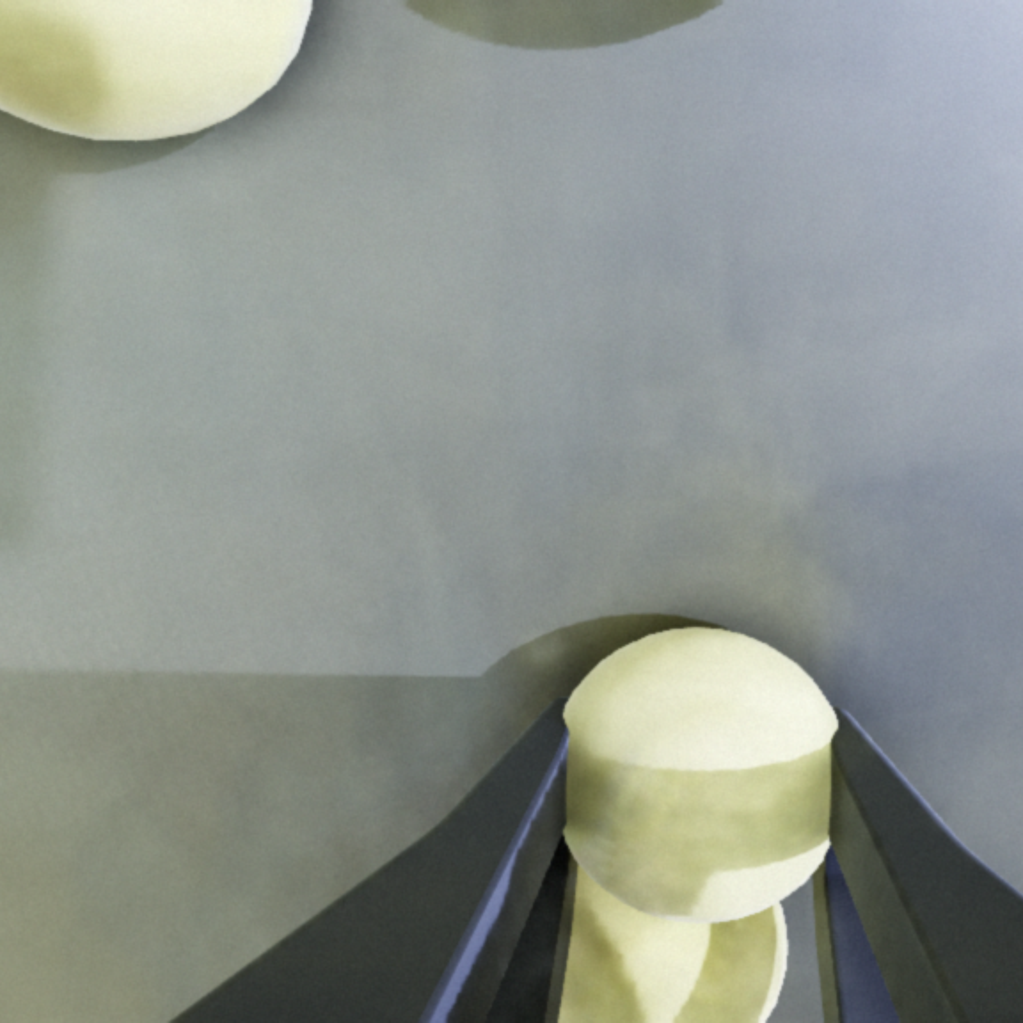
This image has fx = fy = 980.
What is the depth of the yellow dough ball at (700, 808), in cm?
9.9
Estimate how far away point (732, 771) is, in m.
0.094
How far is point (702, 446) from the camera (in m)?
0.102
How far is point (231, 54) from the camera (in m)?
0.069
